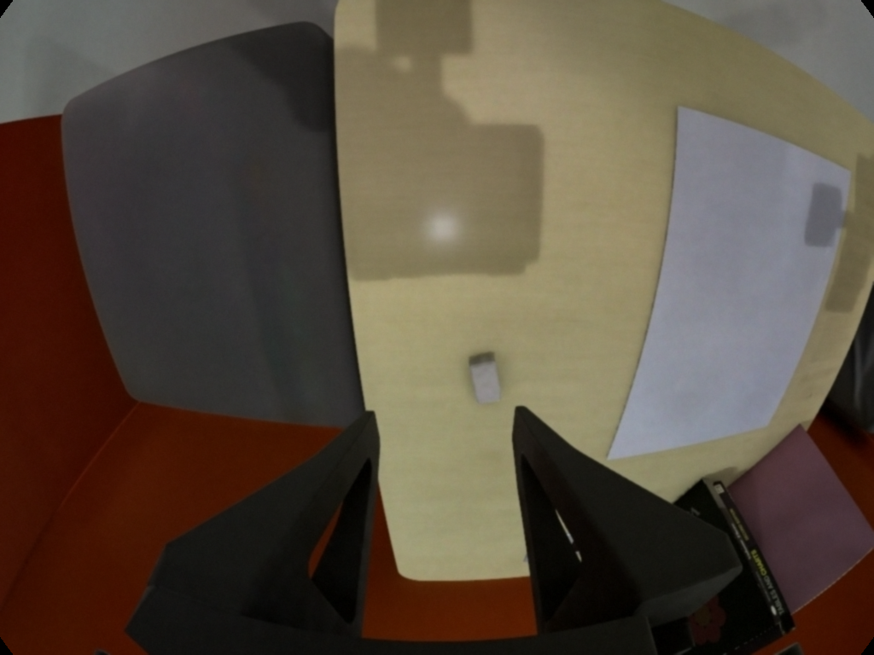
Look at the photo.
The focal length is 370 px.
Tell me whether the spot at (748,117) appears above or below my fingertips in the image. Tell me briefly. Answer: In the image, the spot at (748,117) is above the fingertips.
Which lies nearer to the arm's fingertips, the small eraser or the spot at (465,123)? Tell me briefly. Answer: closer: the small eraser
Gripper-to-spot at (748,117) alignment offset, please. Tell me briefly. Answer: I'd say 7.9 inches to the right and 5.1 inches up.
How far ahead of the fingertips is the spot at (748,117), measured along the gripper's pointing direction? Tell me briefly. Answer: 4.6 inches from the fingertips.
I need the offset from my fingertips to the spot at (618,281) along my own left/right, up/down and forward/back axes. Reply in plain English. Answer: 4.3 inches to the right, 0.2 inches up and 4.6 inches forward in the hand's frame.
